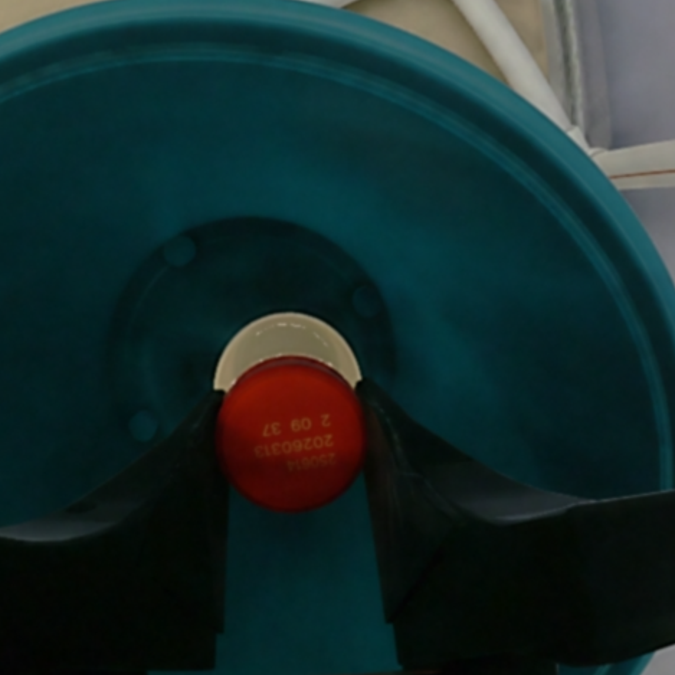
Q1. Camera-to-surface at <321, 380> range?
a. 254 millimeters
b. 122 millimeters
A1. b.

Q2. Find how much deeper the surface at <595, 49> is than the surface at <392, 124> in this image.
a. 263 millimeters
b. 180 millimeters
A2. a.

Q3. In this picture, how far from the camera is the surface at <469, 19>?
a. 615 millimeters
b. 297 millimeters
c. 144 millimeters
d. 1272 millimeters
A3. b.

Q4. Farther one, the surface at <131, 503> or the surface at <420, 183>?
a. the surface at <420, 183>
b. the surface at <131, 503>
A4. a.

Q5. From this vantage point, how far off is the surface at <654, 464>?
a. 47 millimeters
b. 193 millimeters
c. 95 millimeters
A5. c.

